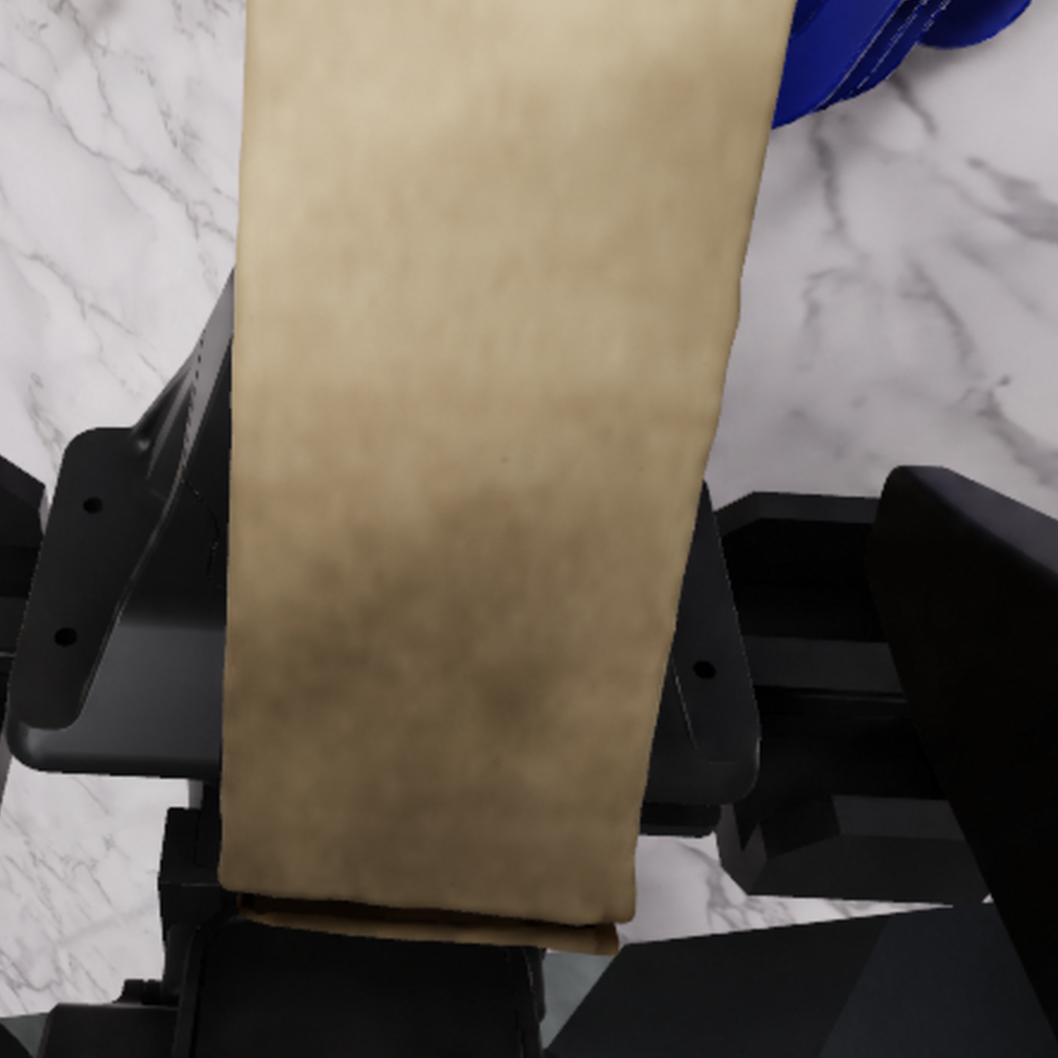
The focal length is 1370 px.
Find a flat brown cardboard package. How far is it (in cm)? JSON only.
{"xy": [390, 734], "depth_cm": 10.1}
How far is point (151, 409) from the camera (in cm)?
20.3
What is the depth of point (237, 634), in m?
0.097
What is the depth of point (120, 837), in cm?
67.0
